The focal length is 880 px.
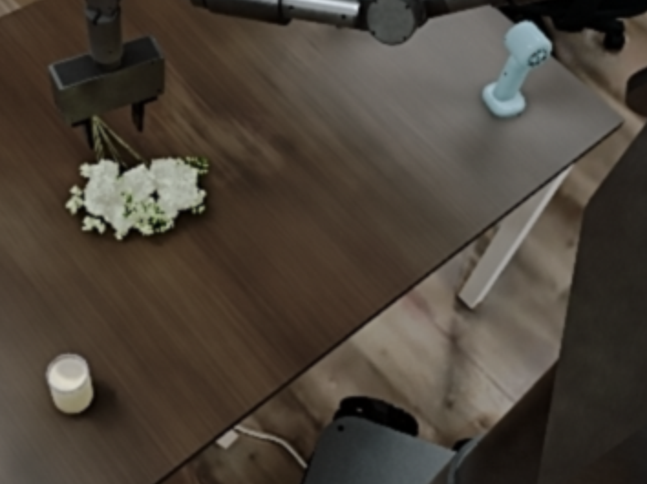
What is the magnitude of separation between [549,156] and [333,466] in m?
0.689

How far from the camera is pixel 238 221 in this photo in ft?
4.477

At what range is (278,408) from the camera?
6.568 ft

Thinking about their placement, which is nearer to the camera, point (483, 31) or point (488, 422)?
point (483, 31)

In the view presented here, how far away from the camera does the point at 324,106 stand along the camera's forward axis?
1.503 m

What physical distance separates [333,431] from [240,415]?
1.647 ft

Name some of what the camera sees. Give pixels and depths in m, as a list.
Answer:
- cream cylinder candle (77, 397): 1.136 m
- light blue handheld fan (503, 103): 1.547 m

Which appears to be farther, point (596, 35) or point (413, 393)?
point (596, 35)

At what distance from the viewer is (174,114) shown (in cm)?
144.9

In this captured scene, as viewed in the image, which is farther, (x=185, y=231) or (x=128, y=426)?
(x=185, y=231)

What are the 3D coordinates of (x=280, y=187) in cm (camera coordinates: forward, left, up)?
(140.8, 6.9, 8.8)

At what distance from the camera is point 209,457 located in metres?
1.925

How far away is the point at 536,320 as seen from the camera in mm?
2212

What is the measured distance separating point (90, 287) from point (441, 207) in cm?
56.5

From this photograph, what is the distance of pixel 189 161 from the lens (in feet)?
4.523

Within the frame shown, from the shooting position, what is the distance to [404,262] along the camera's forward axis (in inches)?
54.04

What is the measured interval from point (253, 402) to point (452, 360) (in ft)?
3.240

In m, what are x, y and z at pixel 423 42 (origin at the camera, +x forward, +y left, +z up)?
(1.613, -0.184, 0.369)
